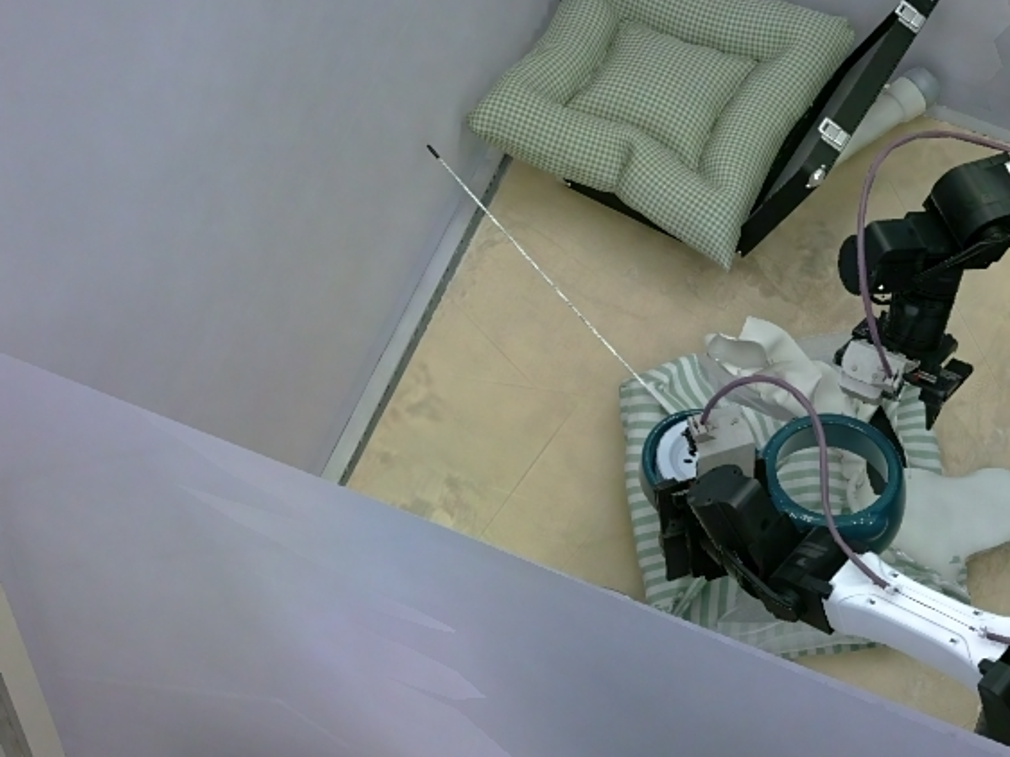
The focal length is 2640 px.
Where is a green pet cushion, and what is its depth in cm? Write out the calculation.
Location: (682, 61)
Opposite edges: (552, 20), (783, 143)
Apparent size = sqrt((783 - 552)^2 + (143 - 20)^2) = 262 px
Physical size ≈ 29.9 cm
Distance = focal length * physical size / apparent size = 2640 * 29.9 / 262 = 301.3 cm
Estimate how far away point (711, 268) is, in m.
2.936
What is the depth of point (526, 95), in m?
2.863
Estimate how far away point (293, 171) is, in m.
2.382
